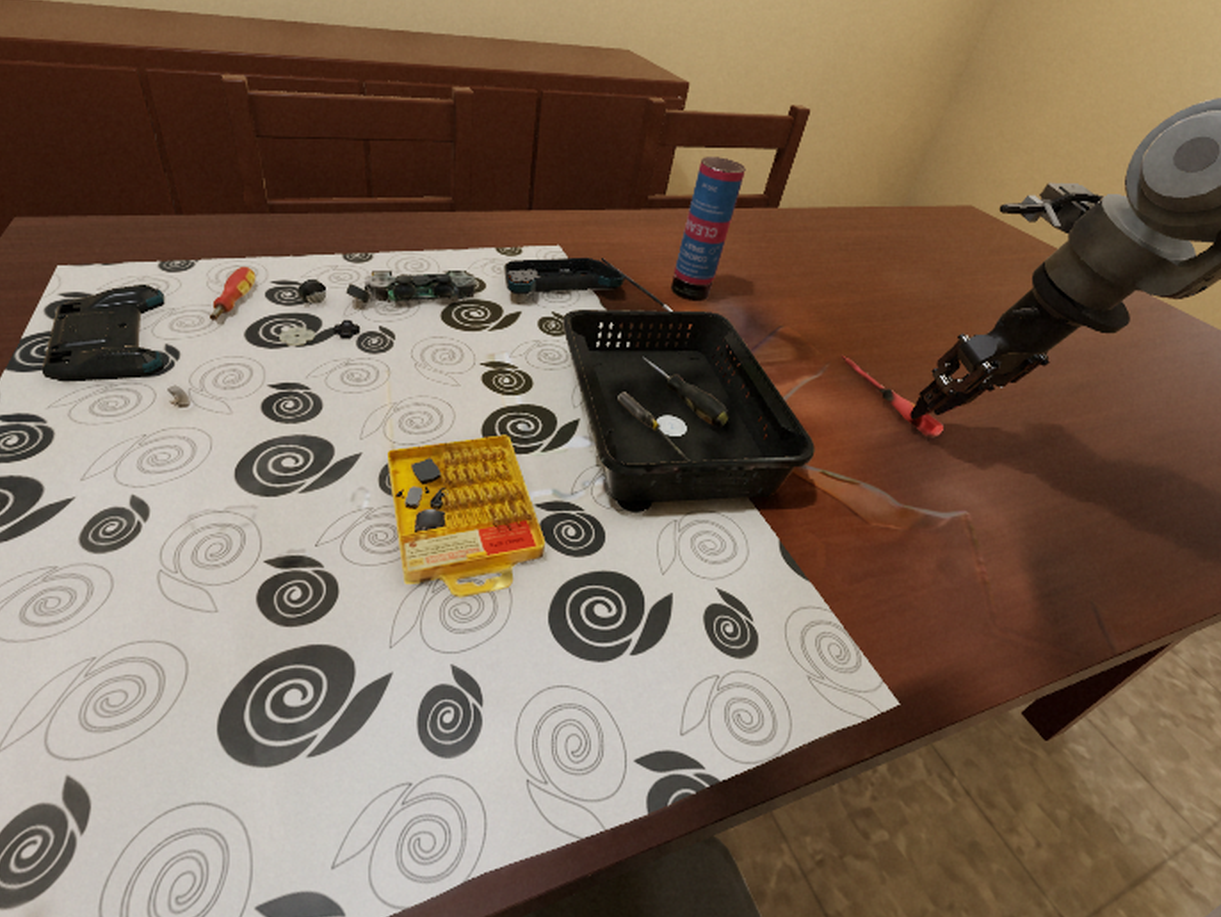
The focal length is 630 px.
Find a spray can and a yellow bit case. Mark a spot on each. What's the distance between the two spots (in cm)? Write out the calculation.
Spray can: at (700, 259), depth ≈ 81.4 cm
Yellow bit case: at (483, 517), depth ≈ 50.6 cm
Offset in the image plane ≈ 35.6 cm
Depth offset = 81.4 - 50.6 = 30.8 cm
Straight-line distance = sqrt(offset in the image plane^2 + depth offset^2) = sqrt(35.6^2 + 30.8^2) = 47.1 cm
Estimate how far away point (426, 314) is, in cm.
73.9
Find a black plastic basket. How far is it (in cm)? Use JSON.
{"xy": [707, 474], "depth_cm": 53.5}
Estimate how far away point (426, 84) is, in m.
1.540
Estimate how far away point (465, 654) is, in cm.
41.7
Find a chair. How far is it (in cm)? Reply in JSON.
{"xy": [698, 123], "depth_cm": 130.9}
